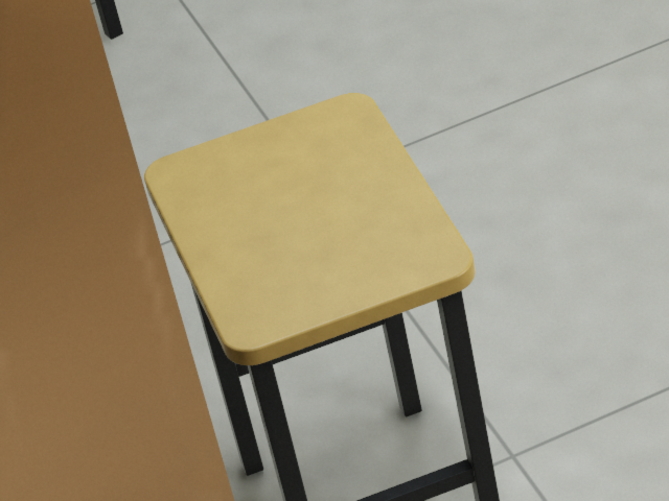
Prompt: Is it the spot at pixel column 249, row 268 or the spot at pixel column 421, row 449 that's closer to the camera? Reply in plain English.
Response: Measured from the camera, the closer of the spot at pixel column 249, row 268 and the spot at pixel column 421, row 449 is the spot at pixel column 249, row 268.

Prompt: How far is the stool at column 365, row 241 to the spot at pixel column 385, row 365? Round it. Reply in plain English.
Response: The straight-line distance between the stool at column 365, row 241 and the spot at pixel column 385, row 365 is 2 ft.

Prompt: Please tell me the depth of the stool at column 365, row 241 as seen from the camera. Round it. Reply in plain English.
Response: The estimated depth of the stool at column 365, row 241 from the camera is 8 ft.

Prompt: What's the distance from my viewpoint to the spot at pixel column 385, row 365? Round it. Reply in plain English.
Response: From where the picture was taken, the spot at pixel column 385, row 365 is about 9 ft away.

